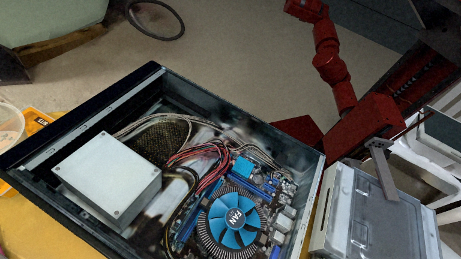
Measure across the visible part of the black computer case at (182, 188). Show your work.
Actual span ≈ 37.5 cm
Endpoints: (57, 119), (300, 253)
Span in the image = √((300 − 57)² + (253 − 119)²) = 277 px
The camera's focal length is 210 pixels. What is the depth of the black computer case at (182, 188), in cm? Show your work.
Distance = focal length × actual span / span in the image = 210 × 37.5 / 277 = 28.4 cm
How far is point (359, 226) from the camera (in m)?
0.296
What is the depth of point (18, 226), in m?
0.297
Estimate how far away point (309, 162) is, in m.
0.400
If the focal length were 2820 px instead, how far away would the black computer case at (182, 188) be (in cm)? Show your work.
Distance = focal length × actual span / span in the image = 2820 × 37.5 / 277 = 381.8 cm
